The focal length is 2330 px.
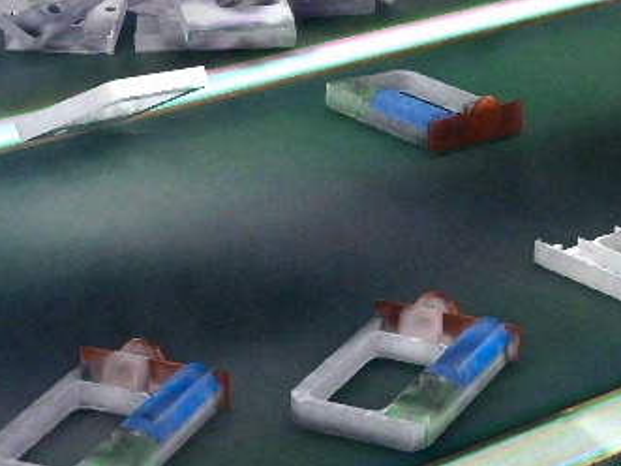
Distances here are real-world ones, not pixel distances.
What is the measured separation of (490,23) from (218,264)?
1.390ft

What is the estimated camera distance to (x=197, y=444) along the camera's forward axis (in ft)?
2.988

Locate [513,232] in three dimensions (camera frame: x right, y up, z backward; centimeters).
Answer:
(9.8, 0.0, -112.9)

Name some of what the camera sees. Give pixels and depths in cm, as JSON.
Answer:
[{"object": "white blue assembly", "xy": [468, 357], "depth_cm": 94.5}]

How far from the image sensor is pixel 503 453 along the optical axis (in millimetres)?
900

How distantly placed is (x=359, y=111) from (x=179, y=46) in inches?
6.18

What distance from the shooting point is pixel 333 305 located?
1042 mm

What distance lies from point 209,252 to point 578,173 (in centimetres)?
22.1

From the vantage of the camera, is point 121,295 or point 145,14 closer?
point 121,295

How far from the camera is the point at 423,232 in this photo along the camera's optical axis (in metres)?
1.127

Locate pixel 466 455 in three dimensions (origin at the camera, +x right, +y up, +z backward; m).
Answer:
(0.060, -0.086, -0.898)

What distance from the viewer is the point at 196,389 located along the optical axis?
917mm

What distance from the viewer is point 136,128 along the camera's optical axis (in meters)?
1.263

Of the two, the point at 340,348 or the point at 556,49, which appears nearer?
the point at 340,348

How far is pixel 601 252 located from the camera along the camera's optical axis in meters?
1.083

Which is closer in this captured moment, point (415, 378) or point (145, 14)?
point (415, 378)

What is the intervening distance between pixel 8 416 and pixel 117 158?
1.012 feet

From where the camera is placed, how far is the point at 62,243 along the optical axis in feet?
3.627
